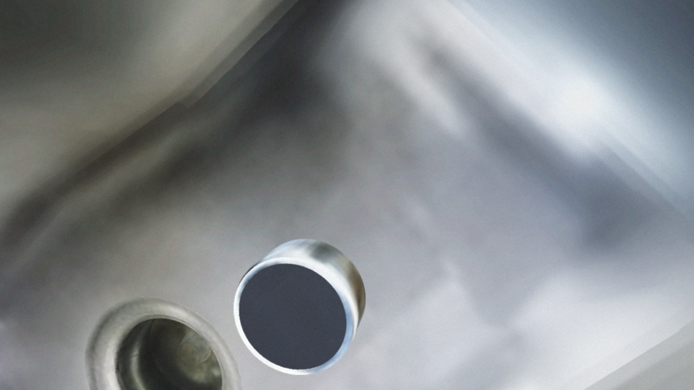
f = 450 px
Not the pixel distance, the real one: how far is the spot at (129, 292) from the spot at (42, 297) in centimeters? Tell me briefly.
Straight line: 7.0 centimetres.
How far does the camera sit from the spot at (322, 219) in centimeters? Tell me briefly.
Approximately 25.0 centimetres.
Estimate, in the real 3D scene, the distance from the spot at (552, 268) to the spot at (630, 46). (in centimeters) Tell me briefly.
Looks like 11.9 centimetres.
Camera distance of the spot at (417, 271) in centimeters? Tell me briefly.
It's about 24.4 centimetres away.
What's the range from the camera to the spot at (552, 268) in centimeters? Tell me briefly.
Its depth is about 22.8 centimetres.
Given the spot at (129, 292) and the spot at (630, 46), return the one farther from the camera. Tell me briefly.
The spot at (129, 292).
